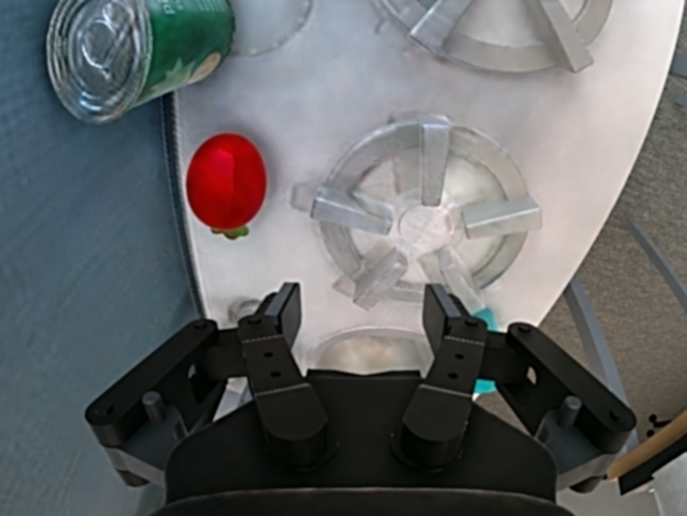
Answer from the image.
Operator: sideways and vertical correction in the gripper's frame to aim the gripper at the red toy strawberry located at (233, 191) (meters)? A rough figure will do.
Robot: left by 0.07 meters and up by 0.05 meters
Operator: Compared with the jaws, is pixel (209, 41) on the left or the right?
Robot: left
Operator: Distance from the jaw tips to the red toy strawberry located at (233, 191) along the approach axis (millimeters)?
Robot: about 19 millimeters
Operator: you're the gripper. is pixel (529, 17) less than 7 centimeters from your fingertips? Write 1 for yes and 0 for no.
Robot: 0
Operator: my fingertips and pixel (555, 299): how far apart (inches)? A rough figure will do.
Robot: about 7 inches
